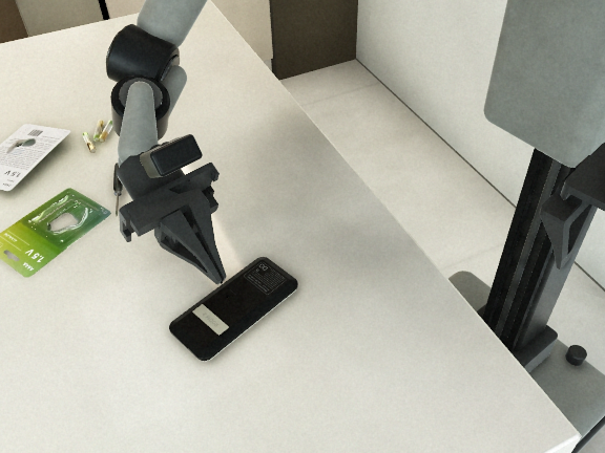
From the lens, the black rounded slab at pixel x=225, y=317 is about 59 cm away.
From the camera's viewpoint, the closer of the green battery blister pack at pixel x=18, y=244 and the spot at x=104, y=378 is the spot at x=104, y=378.
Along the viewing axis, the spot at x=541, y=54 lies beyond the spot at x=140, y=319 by 15 cm.
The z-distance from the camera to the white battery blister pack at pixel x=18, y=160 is 77 cm.
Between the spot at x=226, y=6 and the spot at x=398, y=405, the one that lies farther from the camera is the spot at x=226, y=6.
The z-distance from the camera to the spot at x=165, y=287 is 63 cm.
